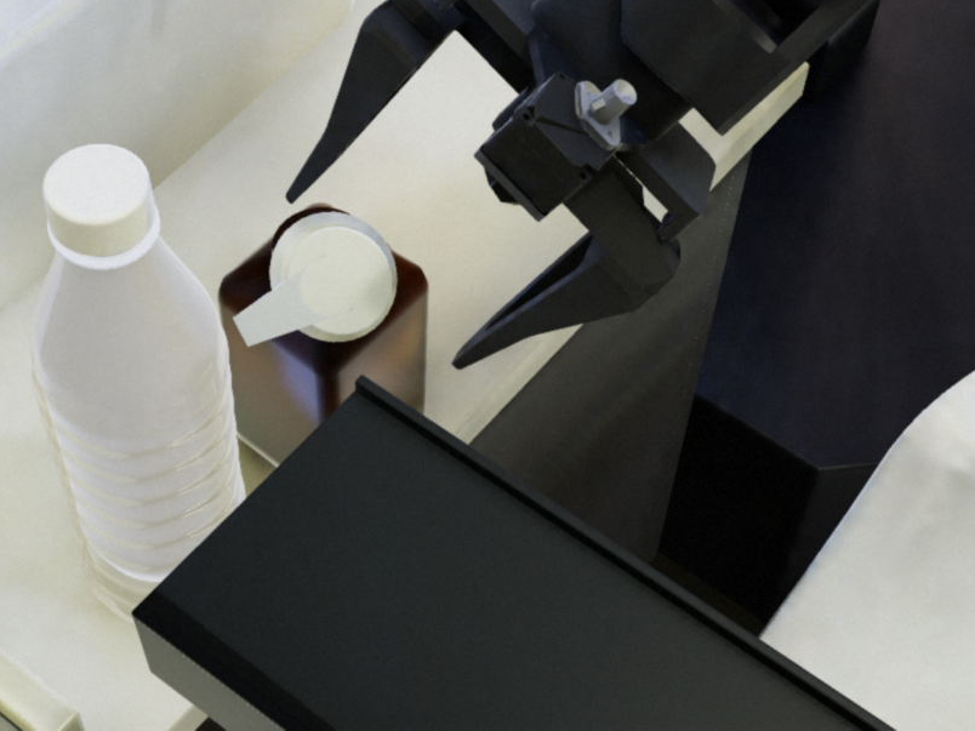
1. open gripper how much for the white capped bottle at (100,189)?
~30 mm
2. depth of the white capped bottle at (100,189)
~538 mm
